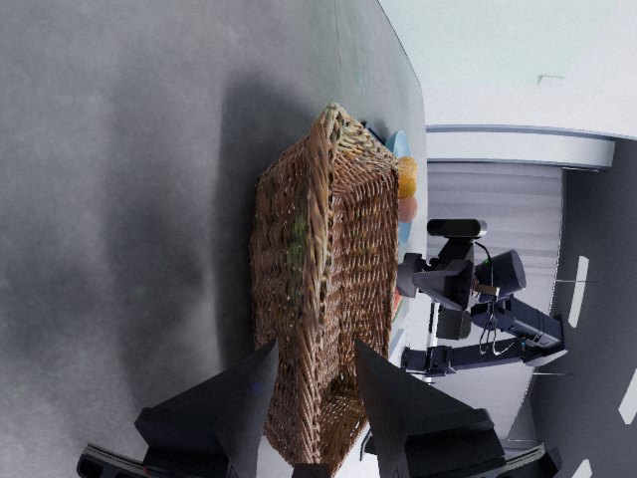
What is the distance between the camera and the point at (182,10), in m? Roughly is fine. Number only.
Answer: 0.12
What's the depth of the point at (57,265) in this frame, in m? Roughly is fine. Number only.
Answer: 0.09
What's the z-distance of the point at (196,238) from the camera, in m? Roughly is fine. Number only.
Answer: 0.16
Depth estimate for the point at (373,227), please. Report lengths in m. Roughly is fine. Number only.
Answer: 0.32
What distance separates the point at (11,320) from the camera, in m? Roughly is fine. Number only.
Answer: 0.07
What's the camera's distance to the point at (203,164), in m? Roughly is fine. Number only.
Answer: 0.16
Is it more than 0.2m from the camera to the point at (176,149)?
Answer: no
Can you estimate how far the point at (176,149) is from the point at (57,265), in m? Roughly is fine. Number only.
Answer: 0.09
